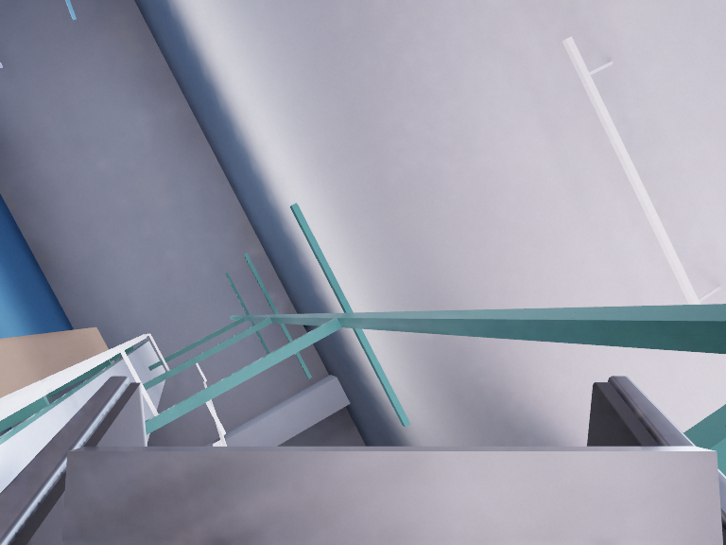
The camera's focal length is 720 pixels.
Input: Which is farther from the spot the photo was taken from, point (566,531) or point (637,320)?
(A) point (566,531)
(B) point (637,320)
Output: B
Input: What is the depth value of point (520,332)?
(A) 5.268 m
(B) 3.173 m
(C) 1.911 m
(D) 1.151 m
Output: D
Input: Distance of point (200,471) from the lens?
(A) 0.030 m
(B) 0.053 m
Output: A
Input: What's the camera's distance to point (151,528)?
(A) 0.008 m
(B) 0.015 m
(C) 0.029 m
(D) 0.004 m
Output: C
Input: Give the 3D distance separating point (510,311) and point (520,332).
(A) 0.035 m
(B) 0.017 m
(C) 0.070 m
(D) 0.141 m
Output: C
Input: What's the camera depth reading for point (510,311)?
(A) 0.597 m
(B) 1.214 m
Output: B
